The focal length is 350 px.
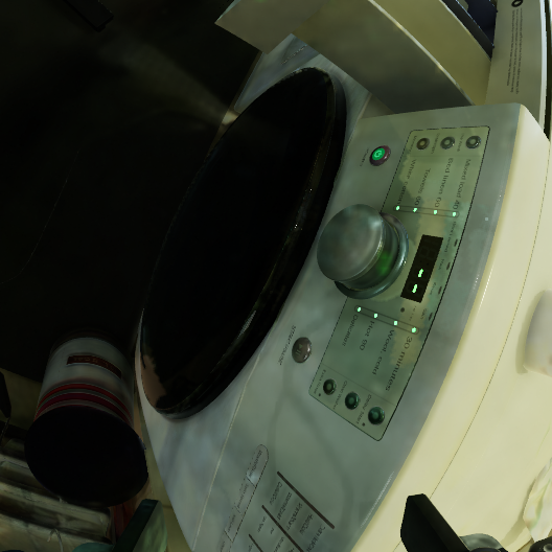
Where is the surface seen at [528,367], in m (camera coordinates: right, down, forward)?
(0.177, 0.066, 0.198)

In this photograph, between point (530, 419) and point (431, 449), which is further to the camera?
point (530, 419)

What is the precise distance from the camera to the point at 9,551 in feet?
0.175

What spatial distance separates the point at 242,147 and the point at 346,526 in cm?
43.6

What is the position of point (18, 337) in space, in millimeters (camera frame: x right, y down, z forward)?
(-788, 198, 873)

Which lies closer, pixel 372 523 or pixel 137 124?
pixel 372 523

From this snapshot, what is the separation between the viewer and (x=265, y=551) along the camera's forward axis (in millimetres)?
205

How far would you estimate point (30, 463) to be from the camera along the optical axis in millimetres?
510

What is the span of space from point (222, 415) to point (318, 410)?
11.5cm

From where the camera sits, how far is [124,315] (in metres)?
1.016

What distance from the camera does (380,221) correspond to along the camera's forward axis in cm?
19.6

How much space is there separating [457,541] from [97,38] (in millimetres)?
1260

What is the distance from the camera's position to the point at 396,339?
0.616 ft

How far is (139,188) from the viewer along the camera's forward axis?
0.976m

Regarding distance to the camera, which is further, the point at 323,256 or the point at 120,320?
the point at 120,320

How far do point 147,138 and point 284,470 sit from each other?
3.286 feet

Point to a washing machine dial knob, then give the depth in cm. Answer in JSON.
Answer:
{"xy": [352, 237], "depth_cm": 20.5}

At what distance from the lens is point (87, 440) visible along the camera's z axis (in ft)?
1.837
